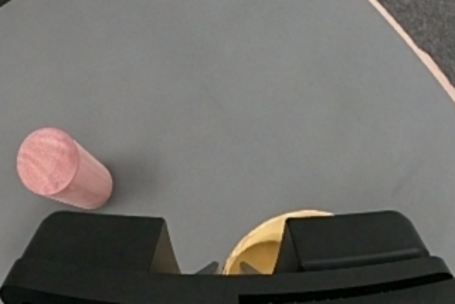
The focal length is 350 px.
How far are the gripper fingertips from the pink cylinder?
Options: 114 mm | 57 mm | 227 mm
114 mm
